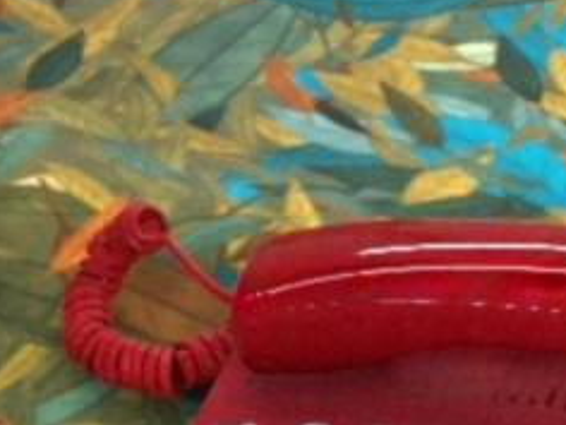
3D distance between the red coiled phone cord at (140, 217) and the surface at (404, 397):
110 millimetres
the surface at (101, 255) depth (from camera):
1109 millimetres
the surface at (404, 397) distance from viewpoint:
1041 millimetres
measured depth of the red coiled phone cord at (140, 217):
1102 millimetres
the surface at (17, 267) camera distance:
1141 millimetres
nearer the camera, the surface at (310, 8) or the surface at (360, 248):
the surface at (360, 248)
